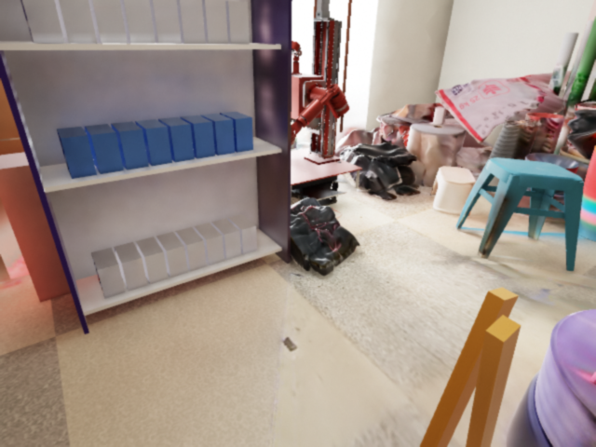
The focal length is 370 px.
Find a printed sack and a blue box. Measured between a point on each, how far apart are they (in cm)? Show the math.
Printed sack: at (479, 109), depth ≈ 252.3 cm
Blue box: at (116, 150), depth ≈ 124.8 cm
Difference in the image plane ≈ 193.2 cm
Depth difference = 252.3 − 124.8 = 127.5 cm
Straight-line distance = √(difference in the image plane² + depth difference²) = √(193.2² + 127.5²) = 231.5 cm
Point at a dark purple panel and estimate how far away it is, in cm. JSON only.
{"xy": [265, 63], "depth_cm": 152.2}
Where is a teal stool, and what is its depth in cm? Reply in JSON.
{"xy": [541, 178], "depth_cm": 168.2}
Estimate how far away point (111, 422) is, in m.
1.056
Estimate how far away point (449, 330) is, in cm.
141.6
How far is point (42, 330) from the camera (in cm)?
137.4
